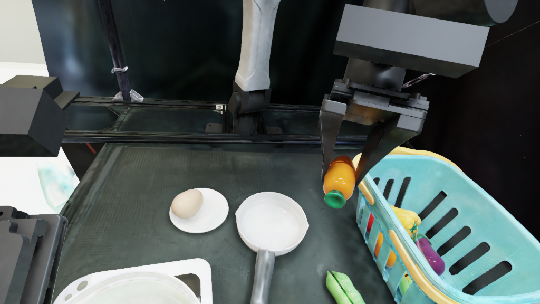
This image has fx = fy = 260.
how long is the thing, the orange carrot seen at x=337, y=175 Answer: 54 millimetres
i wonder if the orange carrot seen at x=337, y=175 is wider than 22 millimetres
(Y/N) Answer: Y
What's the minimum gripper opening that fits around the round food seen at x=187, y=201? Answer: 56 millimetres
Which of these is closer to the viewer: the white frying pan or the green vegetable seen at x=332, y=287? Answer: the green vegetable
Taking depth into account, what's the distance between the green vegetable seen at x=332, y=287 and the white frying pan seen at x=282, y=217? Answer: 145 millimetres
